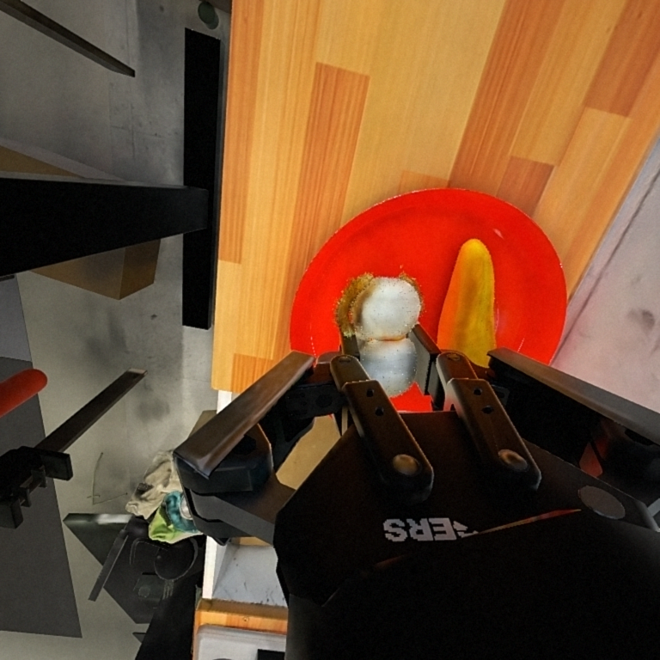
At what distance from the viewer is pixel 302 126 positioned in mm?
178

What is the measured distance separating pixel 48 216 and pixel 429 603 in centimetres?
41.1

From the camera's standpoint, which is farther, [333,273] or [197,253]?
[197,253]

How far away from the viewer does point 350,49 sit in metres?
0.164

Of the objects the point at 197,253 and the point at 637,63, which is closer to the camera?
the point at 637,63

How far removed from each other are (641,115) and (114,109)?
857 millimetres

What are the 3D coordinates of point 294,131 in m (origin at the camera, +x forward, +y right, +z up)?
(0.179, -0.021, 0.115)

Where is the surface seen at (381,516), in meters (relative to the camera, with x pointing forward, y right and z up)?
(0.065, 0.011, -0.040)

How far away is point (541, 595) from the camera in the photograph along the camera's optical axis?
0.105 feet

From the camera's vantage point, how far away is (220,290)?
0.216 m

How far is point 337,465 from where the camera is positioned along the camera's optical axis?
0.256 feet

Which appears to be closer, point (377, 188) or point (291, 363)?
point (291, 363)

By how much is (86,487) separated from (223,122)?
48.21 inches

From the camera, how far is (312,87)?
0.171m

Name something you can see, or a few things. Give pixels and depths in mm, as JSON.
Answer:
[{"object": "white plush toy", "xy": [381, 307], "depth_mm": 137}]

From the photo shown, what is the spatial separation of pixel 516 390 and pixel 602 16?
20.1cm

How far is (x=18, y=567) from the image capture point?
121.4 centimetres

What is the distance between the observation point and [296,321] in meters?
0.208
